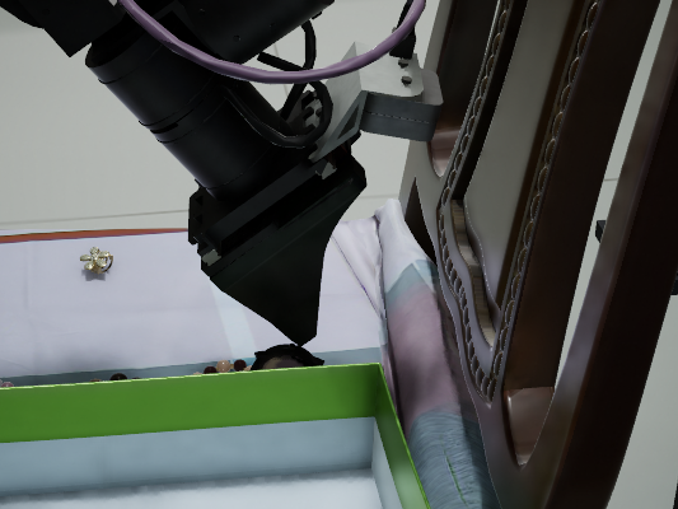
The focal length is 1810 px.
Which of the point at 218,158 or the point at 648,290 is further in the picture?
the point at 218,158

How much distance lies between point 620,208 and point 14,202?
4.582ft

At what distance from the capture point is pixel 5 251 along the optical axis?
1188 mm

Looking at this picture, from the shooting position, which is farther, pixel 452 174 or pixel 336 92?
pixel 452 174

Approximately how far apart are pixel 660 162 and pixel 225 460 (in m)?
0.35

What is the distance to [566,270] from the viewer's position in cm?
90.1

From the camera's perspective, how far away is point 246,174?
95.8 cm

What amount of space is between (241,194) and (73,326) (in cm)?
20.7

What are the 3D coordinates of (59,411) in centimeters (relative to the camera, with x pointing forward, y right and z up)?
(95.6, -14.8, -8.3)

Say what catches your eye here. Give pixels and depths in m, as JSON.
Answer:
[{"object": "gold flower accessory", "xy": [90, 265], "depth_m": 1.160}]

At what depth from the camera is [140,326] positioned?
3.689ft

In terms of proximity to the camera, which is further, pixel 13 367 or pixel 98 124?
pixel 98 124

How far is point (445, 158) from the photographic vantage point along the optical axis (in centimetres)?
113.0

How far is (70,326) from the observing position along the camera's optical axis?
1.12 m

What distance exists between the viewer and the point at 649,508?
1625 millimetres

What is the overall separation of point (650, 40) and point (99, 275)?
1424 millimetres

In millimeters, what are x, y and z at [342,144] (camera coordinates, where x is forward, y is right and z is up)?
(969, 2, 59)

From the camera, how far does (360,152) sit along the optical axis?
7.142 feet
